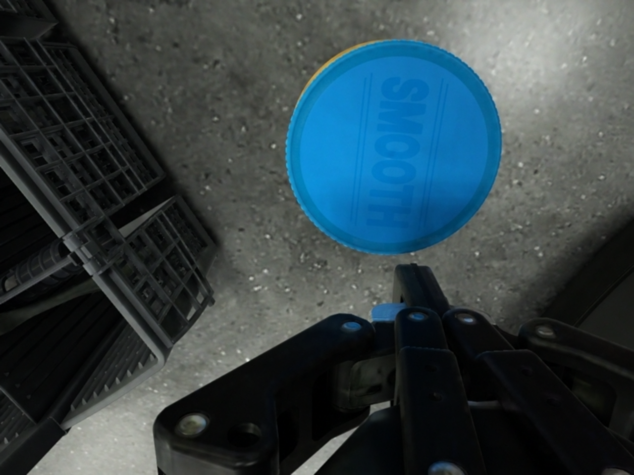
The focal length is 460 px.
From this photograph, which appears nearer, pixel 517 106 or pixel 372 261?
pixel 517 106

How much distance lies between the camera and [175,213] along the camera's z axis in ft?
0.904

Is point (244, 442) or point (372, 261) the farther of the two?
point (372, 261)

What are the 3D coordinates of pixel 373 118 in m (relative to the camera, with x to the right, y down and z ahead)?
(0.018, -0.039, 0.151)

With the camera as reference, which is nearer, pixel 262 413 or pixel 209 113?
pixel 262 413

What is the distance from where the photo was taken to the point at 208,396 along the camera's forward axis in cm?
9.1

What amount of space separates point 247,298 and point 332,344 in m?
0.218

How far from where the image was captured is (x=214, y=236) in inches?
12.02

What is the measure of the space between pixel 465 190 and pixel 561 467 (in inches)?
3.95

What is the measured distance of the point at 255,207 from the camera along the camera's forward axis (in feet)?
0.976

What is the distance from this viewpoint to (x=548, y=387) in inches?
3.48

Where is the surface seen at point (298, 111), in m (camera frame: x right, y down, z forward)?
(-0.006, -0.041, 0.149)

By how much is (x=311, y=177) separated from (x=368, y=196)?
0.021 metres

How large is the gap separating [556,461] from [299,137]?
114 mm

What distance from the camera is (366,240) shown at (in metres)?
0.165

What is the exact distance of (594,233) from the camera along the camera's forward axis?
0.297 meters

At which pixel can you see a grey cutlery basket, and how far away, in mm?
(104, 333), 277 mm

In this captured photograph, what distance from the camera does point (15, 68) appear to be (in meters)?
0.196
